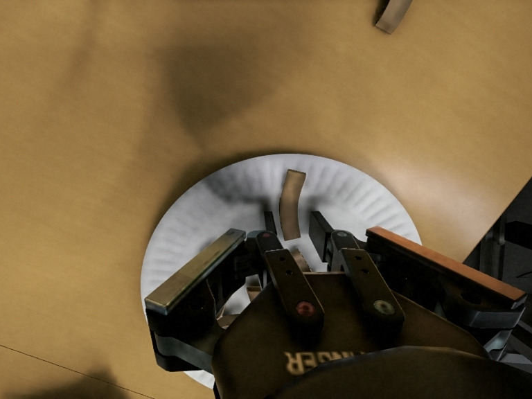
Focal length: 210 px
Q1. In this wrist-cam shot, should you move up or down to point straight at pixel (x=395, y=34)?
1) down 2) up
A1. 2) up

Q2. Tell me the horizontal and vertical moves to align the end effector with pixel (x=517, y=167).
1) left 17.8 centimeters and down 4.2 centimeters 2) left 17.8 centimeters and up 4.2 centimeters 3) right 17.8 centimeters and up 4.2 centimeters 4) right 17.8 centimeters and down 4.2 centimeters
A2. 3) right 17.8 centimeters and up 4.2 centimeters

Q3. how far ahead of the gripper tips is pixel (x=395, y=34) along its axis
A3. 1.8 centimeters

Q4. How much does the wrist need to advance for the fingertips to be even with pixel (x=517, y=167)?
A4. 0.9 centimeters

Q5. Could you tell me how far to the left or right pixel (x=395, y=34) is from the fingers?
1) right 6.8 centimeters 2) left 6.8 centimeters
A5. 1) right 6.8 centimeters

